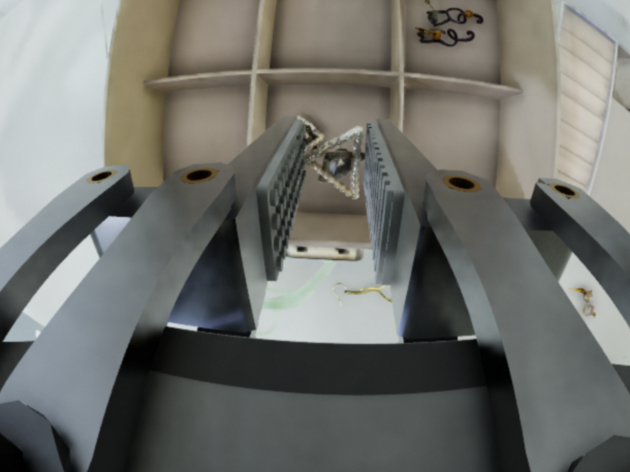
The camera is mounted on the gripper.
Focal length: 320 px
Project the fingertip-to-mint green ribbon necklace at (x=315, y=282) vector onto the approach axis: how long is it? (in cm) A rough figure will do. 5
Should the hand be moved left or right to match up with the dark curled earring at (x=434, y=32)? right
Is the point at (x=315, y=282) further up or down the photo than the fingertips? down
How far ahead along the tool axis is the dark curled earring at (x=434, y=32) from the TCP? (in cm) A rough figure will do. 10
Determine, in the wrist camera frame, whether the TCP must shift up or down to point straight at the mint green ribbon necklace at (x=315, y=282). down
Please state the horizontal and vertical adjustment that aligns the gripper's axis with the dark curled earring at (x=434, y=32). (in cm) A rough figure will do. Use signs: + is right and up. (6, 5)
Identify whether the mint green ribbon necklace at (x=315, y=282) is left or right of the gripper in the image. left
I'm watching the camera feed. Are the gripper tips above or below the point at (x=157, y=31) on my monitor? below
